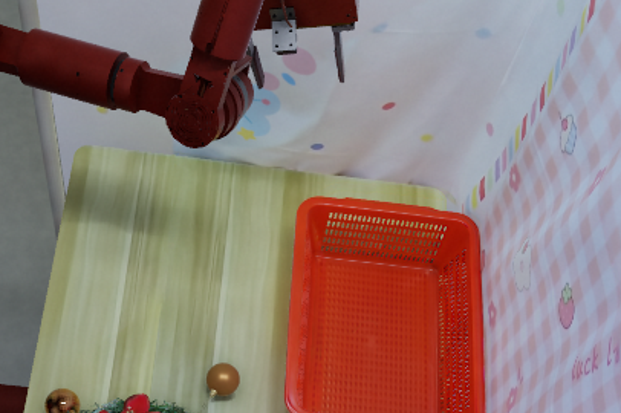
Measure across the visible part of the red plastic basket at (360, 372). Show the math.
True size ≈ 27.2 cm
Edge pixels: (289, 312), (483, 323)
Size in pixels = sqrt((483 - 289)^2 + (323 - 312)^2) = 194 px
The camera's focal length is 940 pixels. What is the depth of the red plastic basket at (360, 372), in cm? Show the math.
Depth = focal length * true size / size in pixels = 940 * 27.2 / 194 = 131.8 cm
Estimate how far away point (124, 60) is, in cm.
105.1
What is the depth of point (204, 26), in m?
0.939
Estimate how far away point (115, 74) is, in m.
1.050
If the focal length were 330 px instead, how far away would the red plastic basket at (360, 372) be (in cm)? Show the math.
Depth = focal length * true size / size in pixels = 330 * 27.2 / 194 = 46.3 cm
